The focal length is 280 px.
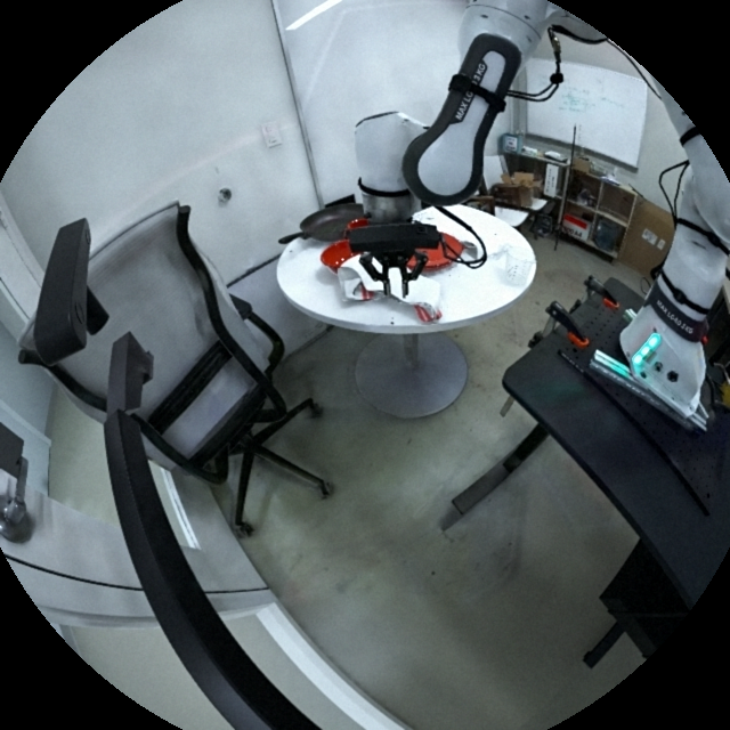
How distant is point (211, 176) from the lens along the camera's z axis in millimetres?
867

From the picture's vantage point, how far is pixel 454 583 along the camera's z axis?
80.2cm

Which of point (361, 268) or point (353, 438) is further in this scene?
point (353, 438)

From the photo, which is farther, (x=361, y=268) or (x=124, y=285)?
(x=361, y=268)

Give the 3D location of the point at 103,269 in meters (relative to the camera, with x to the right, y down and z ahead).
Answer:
(-0.464, -0.169, 0.324)

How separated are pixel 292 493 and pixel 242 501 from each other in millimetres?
229

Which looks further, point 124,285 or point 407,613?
point 407,613

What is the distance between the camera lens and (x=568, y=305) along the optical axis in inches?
63.67

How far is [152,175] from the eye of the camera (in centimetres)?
69.2

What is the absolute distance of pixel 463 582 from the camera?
79.8cm

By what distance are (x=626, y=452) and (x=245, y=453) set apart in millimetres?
1263

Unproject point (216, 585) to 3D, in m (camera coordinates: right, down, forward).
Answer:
(-0.461, 0.683, 0.593)

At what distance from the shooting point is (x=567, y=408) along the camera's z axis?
36.1cm

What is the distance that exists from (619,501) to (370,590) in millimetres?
951

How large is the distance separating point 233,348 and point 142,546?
66.0 cm

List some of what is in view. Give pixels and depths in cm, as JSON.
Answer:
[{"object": "clear measuring cup", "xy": [519, 254], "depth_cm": 67.1}, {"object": "black frying pan", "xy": [331, 218], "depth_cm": 111.2}]

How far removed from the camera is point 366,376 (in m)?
1.460

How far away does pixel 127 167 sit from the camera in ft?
1.956
